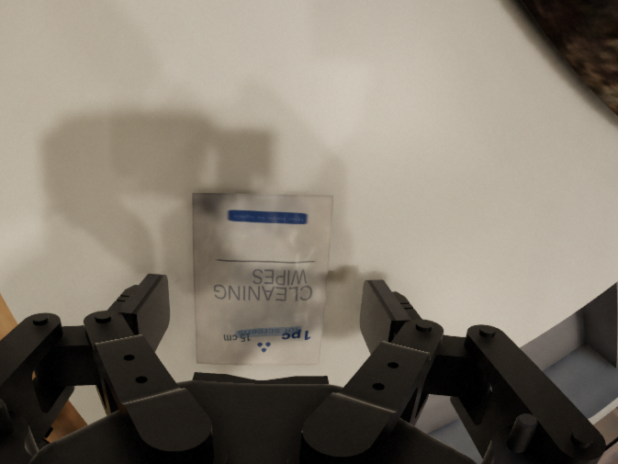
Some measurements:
Estimate the camera's range to the small cleaning wipe sachet seen at (256, 259).
a: 16.3 cm
b: 27.9 cm
Answer: a
From this vantage point, how far off is the surface at (551, 18)?
a: 13.1 cm
b: 19.9 cm
Answer: a
Depth reading at the surface at (568, 101)?
a: 2.0 cm
b: 4.1 cm
c: 15.9 cm
d: 8.0 cm
Answer: c
What's the depth of the surface at (77, 226) in this frame?
a: 23.8 cm
b: 15.5 cm
Answer: b
how far away is the surface at (551, 18) from the small cleaning wipe sachet seen at (256, 259)
a: 16.5 cm
b: 144.5 cm
c: 70.1 cm
d: 34.0 cm
Answer: a
How far is the surface at (117, 219) from where the picture was taken?
a: 15.6 cm
b: 8.4 cm
Answer: a
